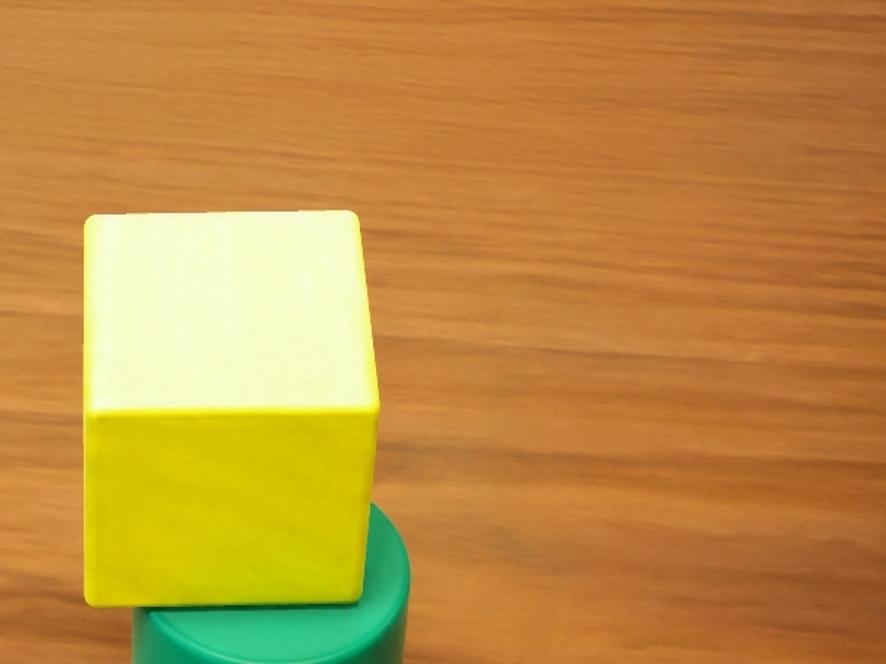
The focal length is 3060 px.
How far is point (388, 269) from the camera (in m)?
0.450
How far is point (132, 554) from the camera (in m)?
0.310
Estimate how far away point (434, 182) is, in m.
0.465
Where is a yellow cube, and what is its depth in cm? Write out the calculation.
Pixel: (191, 478)
Edges: (232, 213), (232, 604)
Apparent size = 604 - 213 = 391 px
True size ≈ 4.0 cm
Distance from the camera = focal length × true size / apparent size = 3060 × 4.0 / 391 = 31.3 cm
